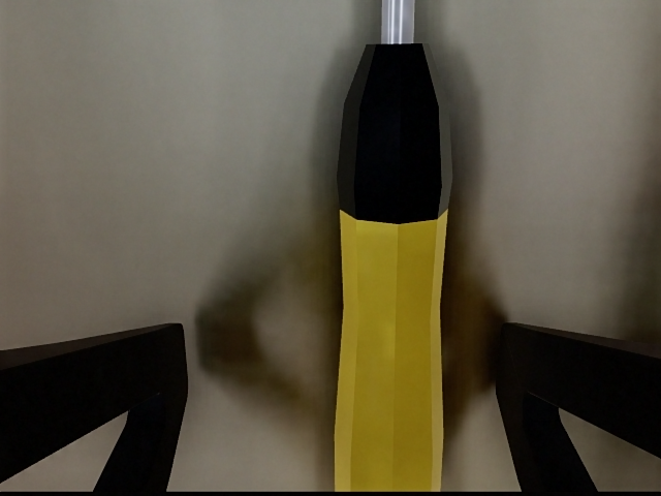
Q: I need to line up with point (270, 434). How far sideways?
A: 0.6in to the left
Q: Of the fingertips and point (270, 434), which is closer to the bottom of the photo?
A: Point (270, 434)
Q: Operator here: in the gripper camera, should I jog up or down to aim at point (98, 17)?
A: Up
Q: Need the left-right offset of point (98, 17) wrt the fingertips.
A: 1.6in to the left
